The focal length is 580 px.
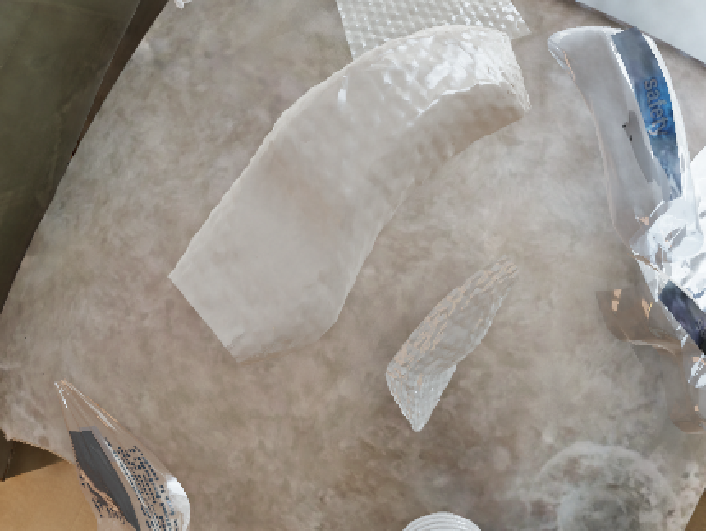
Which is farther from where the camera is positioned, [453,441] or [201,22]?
[201,22]

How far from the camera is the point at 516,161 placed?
380 mm

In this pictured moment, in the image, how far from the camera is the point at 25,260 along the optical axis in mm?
399

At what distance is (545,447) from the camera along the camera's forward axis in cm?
34.9

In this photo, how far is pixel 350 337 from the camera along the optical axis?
37.1 cm

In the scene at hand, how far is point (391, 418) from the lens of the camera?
36.1cm

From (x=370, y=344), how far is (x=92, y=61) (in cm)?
28.0

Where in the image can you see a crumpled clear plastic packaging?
(119, 472)

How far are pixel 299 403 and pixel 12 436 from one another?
23.3cm

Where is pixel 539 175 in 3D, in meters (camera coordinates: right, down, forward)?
(0.126, -0.063, 0.377)

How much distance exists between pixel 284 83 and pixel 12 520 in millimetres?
1013

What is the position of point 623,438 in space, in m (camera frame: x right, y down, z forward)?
(0.180, 0.114, 0.346)

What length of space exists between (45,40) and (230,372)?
257 millimetres

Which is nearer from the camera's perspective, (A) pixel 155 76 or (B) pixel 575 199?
(B) pixel 575 199

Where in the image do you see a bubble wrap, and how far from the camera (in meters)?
(432, 344), 0.333 meters

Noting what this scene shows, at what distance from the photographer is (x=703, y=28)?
0.380 metres

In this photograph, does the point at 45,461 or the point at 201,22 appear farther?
the point at 45,461

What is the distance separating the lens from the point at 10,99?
1.069ft

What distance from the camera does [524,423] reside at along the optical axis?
0.353 m
